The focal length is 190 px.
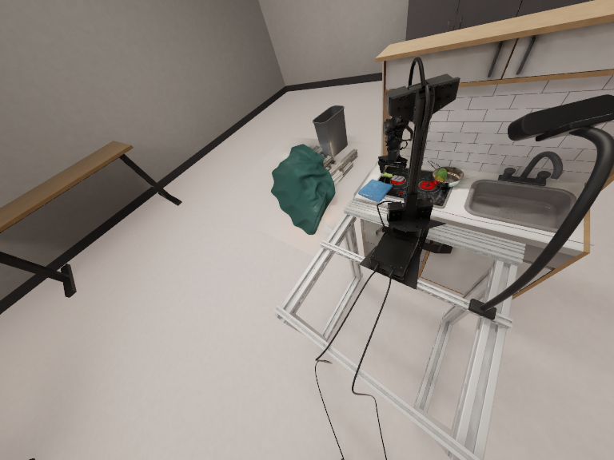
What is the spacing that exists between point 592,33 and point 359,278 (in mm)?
1016

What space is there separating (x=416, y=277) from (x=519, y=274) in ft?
1.482

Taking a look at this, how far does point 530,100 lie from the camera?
520 mm

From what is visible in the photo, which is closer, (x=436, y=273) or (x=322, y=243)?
(x=322, y=243)

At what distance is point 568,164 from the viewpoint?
0.570 metres

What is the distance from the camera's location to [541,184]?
613mm

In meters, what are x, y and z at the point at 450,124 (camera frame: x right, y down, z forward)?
(0.502, -0.370, 0.662)

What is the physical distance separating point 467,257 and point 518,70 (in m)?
0.566

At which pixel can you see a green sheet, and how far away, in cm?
(298, 195), 159.3 cm

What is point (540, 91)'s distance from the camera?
500 mm

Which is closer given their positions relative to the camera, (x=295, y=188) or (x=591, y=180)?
(x=591, y=180)

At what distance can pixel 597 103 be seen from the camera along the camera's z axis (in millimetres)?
231

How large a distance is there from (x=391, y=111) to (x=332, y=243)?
0.425 metres

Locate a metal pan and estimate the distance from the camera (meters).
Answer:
[452, 179], 0.728 meters

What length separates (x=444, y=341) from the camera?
830 mm

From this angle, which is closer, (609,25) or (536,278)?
(609,25)

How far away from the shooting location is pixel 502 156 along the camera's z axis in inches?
25.51

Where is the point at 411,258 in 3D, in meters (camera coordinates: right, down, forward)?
(0.290, 0.079, 0.527)

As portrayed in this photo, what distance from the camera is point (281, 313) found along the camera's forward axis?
56.2 cm
